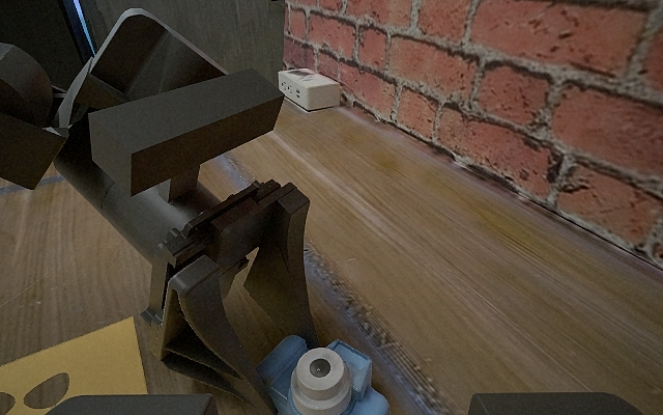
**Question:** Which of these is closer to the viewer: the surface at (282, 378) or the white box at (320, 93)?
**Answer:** surface at (282, 378)

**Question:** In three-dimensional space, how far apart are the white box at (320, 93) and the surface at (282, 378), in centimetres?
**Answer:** 57

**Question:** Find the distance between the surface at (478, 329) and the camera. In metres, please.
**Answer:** 0.30

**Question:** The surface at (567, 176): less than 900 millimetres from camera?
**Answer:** yep

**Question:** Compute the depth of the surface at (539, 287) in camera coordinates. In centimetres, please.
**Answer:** 34

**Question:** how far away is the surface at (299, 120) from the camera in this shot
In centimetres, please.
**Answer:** 69

